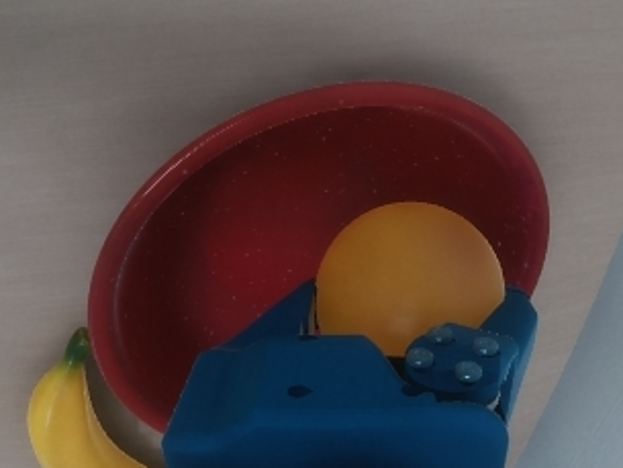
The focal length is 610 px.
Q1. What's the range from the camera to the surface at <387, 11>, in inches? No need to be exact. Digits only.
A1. 8

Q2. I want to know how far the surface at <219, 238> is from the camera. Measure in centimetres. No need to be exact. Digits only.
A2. 24

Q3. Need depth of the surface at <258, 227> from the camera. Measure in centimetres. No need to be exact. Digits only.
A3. 24

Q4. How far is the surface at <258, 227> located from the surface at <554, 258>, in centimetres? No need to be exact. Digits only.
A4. 17

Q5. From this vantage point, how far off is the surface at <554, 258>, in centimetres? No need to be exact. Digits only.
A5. 31

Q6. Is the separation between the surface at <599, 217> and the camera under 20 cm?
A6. Nope

